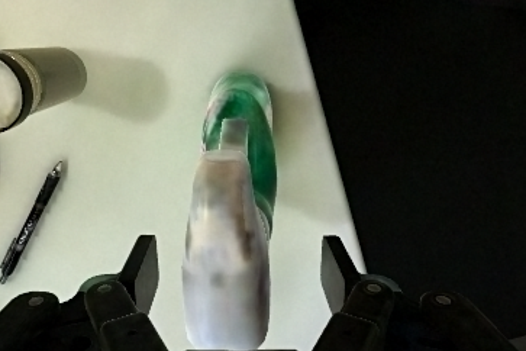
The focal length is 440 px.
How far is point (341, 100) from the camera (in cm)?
134.6
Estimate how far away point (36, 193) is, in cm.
41.8
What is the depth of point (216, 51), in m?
0.384
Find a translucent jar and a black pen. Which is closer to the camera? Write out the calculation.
Translucent jar: pixel (51, 86), depth ≈ 31.3 cm
Black pen: pixel (34, 215), depth ≈ 41.2 cm
Depths: 31.3 < 41.2
Answer: translucent jar
